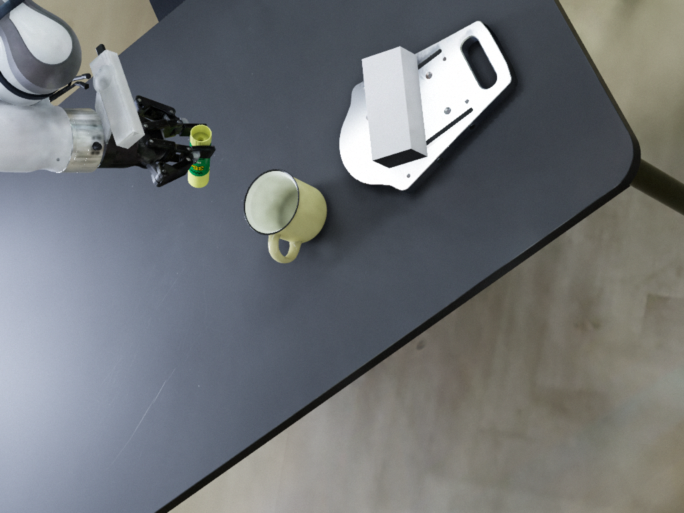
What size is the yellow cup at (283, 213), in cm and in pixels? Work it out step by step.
Physical span ~ 11.8 cm
Edges: (251, 183), (311, 239)
Span in the image = sqrt((311 - 251)**2 + (239 - 183)**2) = 82 px
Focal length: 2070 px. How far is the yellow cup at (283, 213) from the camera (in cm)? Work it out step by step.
Depth = focal length * physical span / span in the image = 2070 * 11.8 / 82 = 297.9 cm
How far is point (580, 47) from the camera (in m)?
2.814
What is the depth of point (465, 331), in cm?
367.6
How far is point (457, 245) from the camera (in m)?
2.853
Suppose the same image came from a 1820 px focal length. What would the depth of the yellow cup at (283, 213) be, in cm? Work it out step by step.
Depth = focal length * physical span / span in the image = 1820 * 11.8 / 82 = 261.9 cm
